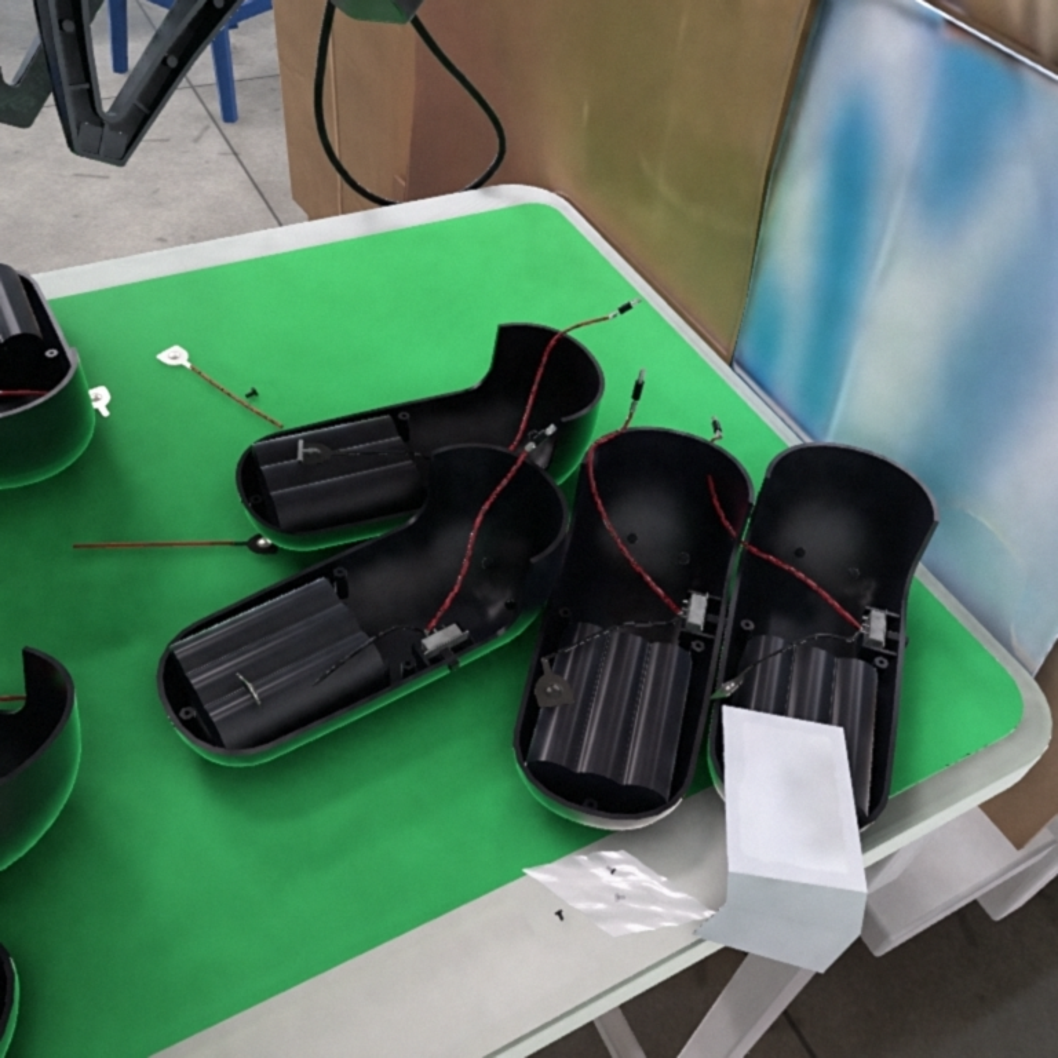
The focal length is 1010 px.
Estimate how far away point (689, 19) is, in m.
0.41
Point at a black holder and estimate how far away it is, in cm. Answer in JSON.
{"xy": [649, 536], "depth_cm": 37.8}
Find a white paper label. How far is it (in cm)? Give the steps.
Position in the image: (768, 777)
Edges: (773, 958), (806, 722)
Size in the image = sqrt((806 - 773)**2 + (958 - 722)**2) = 238 px
Actual size ~ 6.8 cm
Distance = focal length * actual size / size in the image = 1010 * 6.8 / 238 = 28.9 cm
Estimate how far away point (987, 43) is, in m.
0.30
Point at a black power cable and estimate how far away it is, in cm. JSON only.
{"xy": [364, 192], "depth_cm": 53.4}
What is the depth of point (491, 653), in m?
0.35
